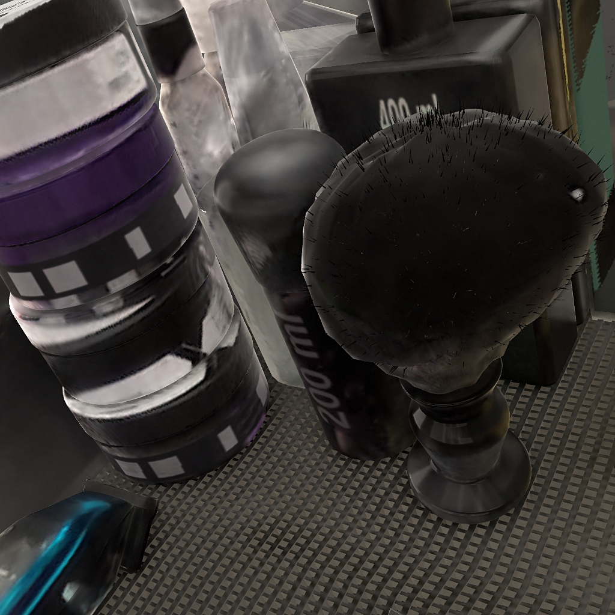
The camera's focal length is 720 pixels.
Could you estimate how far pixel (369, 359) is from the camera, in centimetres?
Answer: 20.6 cm
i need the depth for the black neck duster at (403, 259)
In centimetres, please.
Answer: 18.4 cm
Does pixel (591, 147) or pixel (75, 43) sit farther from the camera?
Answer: pixel (591, 147)
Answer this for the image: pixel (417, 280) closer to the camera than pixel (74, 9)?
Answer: yes
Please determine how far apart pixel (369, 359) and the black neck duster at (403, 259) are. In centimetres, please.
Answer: 3.6 cm
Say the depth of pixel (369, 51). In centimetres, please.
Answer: 27.5 cm
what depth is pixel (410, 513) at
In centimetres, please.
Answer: 28.8 cm
